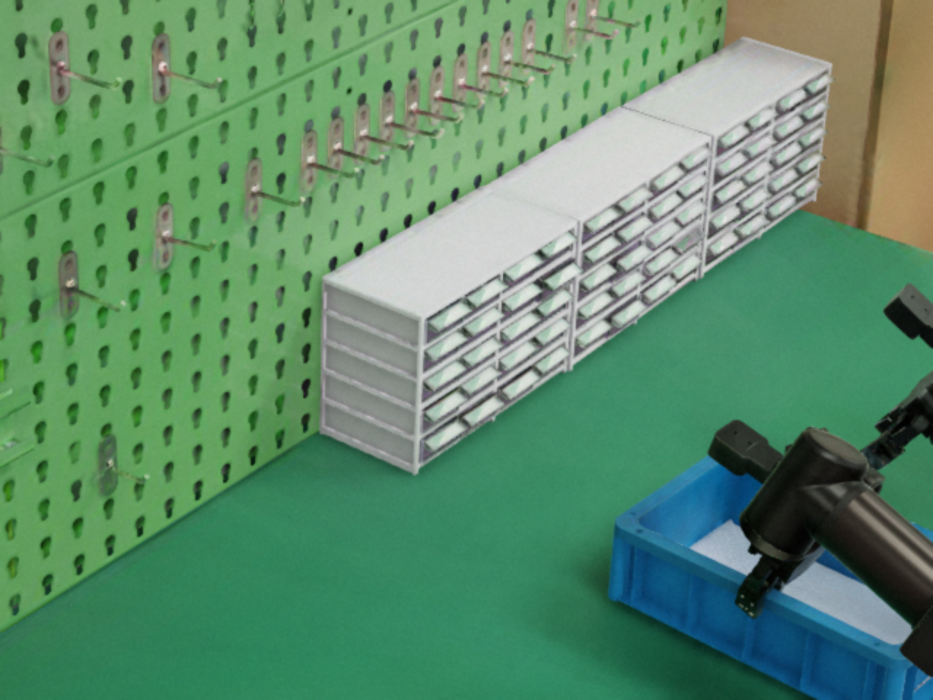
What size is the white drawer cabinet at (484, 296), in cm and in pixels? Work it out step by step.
Physical size ≈ 39.5 cm
Edge pixels: (320, 409), (577, 233)
Size in pixels = √((577 − 320)² + (409 − 233)²) = 311 px
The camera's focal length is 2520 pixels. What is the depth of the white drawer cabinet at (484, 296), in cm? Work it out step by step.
Depth = focal length × physical size / size in pixels = 2520 × 39.5 / 311 = 320.1 cm
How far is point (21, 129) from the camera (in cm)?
253.0
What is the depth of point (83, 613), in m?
2.821
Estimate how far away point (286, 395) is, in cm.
308.1
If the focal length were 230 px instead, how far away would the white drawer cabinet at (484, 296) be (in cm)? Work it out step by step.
Depth = focal length × physical size / size in pixels = 230 × 39.5 / 311 = 29.2 cm
